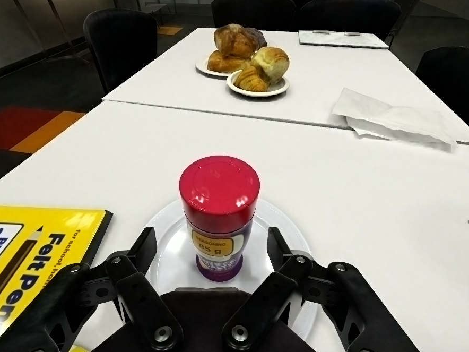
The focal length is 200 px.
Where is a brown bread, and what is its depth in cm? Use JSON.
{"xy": [242, 47], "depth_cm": 51.6}
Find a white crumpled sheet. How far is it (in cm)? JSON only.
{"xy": [379, 119], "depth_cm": 38.5}
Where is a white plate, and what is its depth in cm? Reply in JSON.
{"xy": [200, 62], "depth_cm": 58.6}
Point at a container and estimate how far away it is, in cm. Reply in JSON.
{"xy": [212, 257], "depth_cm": 15.0}
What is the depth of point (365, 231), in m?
0.24
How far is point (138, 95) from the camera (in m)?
0.47
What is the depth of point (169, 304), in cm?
8.5
